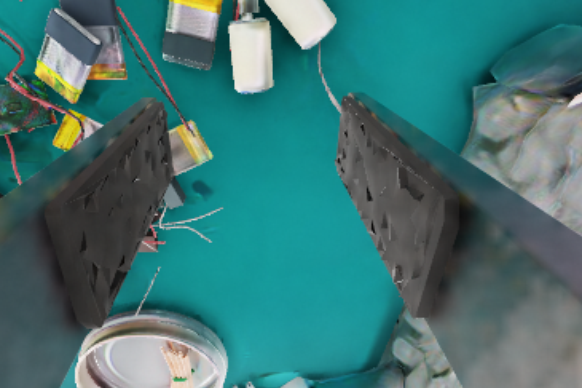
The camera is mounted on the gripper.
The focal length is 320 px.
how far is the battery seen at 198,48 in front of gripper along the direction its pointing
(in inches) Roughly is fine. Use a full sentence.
Counting only the direction the gripper points, the battery seen at 198,48 is ahead of the jaw tips by 2 in.

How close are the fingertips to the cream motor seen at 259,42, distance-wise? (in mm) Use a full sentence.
The gap from the gripper tips to the cream motor seen at 259,42 is around 43 mm.

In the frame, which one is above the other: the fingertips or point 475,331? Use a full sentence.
In the frame, the fingertips are above point 475,331.

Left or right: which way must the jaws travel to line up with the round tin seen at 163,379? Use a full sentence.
Relative to my fingers, the round tin seen at 163,379 is on my left.

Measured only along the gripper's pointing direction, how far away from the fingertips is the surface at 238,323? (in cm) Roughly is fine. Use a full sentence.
The along-axis distance from the fingertips to the surface at 238,323 works out to 5 cm.

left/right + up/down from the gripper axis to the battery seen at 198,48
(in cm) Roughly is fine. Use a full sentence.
To center the battery seen at 198,48 on the tool axis, the gripper moves 2 cm left and 2 cm up.

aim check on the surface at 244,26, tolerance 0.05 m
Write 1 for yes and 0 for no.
1

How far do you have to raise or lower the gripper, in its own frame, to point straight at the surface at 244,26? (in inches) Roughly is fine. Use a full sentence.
In the gripper's own frame, the vertical correction needed to align with the surface at 244,26 is 1 in up.

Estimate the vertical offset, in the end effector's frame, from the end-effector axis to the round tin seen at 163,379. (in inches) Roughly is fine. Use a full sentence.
In the gripper's own frame, the vertical correction needed to align with the round tin seen at 163,379 is 8 in down.

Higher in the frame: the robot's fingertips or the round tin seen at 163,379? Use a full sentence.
In the frame, the robot's fingertips appear higher than the round tin seen at 163,379.

